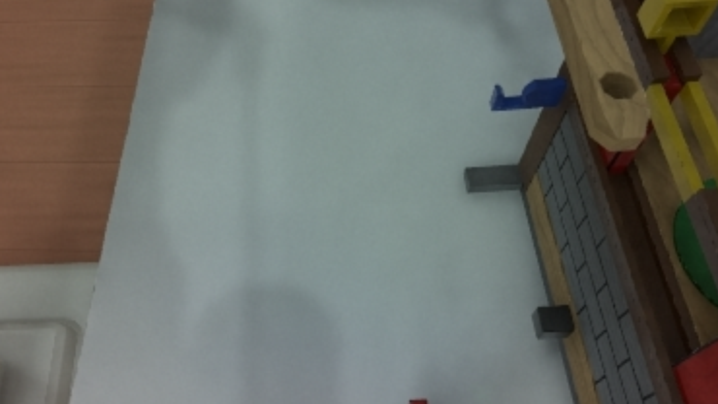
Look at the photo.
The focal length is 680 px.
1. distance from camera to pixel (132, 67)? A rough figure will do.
55 in.
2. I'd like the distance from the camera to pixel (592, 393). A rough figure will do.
14 in.
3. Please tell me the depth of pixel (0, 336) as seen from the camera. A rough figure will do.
31 in.
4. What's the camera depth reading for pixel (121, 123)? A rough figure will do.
53 in.
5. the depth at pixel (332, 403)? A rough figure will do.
15 in.
